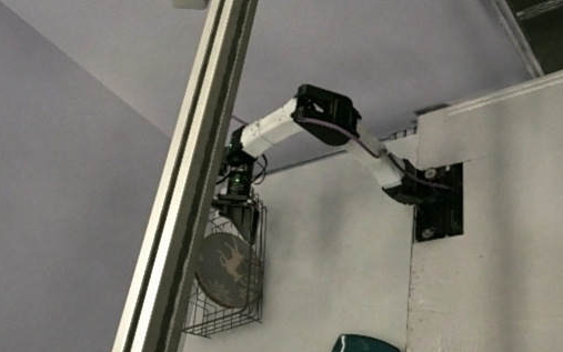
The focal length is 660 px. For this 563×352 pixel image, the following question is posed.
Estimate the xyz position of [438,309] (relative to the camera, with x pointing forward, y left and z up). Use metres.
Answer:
(1.436, -0.343, -0.293)

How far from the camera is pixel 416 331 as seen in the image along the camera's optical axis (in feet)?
4.72

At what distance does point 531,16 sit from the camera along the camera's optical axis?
8.459ft

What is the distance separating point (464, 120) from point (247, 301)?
2.356 feet

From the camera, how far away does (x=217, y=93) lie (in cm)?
52.1

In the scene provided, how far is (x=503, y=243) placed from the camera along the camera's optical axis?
142.9 cm

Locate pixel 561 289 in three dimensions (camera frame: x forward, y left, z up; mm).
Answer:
(1299, -553, -225)

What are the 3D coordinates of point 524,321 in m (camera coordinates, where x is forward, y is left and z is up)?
(1.308, -0.484, -0.291)

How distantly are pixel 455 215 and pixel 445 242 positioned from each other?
0.367ft

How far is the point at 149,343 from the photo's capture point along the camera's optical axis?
0.40 meters

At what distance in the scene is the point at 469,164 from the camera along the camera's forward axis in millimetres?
1598

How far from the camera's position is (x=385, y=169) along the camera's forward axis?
4.808 ft

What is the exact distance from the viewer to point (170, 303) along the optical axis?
17.22 inches

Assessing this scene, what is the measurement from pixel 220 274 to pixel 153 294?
4.339ft

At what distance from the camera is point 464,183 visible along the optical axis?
5.170ft
